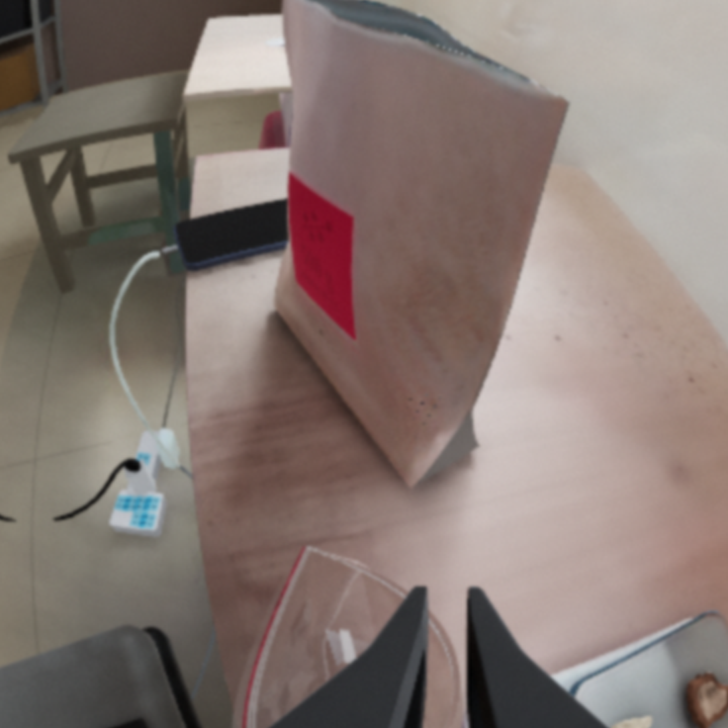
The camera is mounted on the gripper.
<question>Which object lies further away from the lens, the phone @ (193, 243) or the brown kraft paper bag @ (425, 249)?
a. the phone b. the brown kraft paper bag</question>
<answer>a</answer>
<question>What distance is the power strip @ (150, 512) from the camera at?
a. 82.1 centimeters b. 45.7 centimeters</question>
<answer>a</answer>
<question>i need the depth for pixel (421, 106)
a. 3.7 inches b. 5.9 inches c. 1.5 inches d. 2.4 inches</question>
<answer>b</answer>
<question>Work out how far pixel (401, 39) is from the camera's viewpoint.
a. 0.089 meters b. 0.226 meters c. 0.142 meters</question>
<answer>c</answer>
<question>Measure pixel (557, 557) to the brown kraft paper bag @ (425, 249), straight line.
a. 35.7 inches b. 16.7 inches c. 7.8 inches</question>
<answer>c</answer>
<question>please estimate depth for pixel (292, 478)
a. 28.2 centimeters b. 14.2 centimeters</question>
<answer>a</answer>
